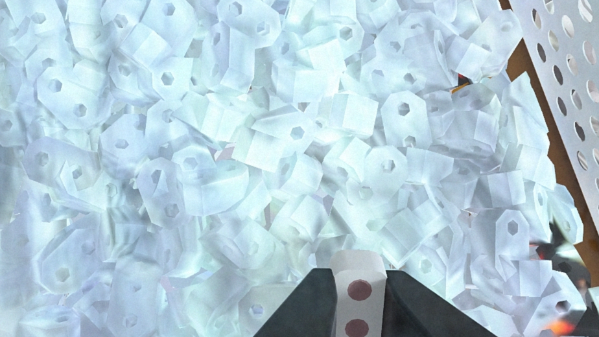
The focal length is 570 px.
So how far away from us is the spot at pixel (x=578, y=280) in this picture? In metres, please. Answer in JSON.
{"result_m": 0.14}
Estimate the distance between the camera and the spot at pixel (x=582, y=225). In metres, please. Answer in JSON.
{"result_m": 0.14}
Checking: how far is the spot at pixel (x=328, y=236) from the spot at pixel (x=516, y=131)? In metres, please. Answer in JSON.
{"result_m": 0.05}
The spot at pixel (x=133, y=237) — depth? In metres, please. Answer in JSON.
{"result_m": 0.13}
